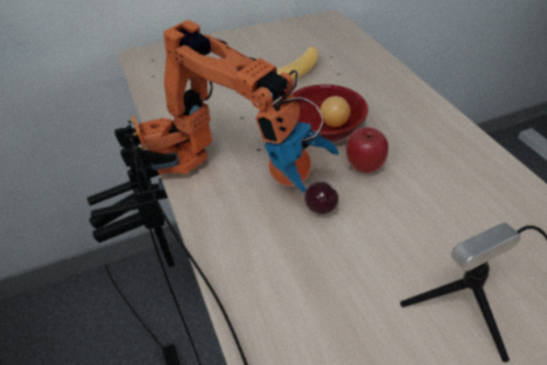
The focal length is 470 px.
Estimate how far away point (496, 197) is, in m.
0.801
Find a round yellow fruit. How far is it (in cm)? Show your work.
Position in the image: (333, 117)
Edge pixels: (324, 100), (346, 122)
Apparent size = sqrt((346 - 324)^2 + (122 - 100)^2) = 31 px
Real size: about 5.9 cm
Distance = focal length * real size / apparent size = 470 * 5.9 / 31 = 89.5 cm
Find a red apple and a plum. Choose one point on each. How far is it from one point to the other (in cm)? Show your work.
Red apple: pixel (365, 149), depth: about 78.6 cm
Plum: pixel (322, 199), depth: about 72.3 cm
Offset in the image plane: about 10.7 cm
Depth offset = 78.6 - 72.3 = 6.3 cm
Total distance = sqrt(offset in the image plane^2 + depth offset^2) = sqrt(10.7^2 + 6.3^2) = 12.4 cm
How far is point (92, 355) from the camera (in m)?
1.343
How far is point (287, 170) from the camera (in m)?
0.659
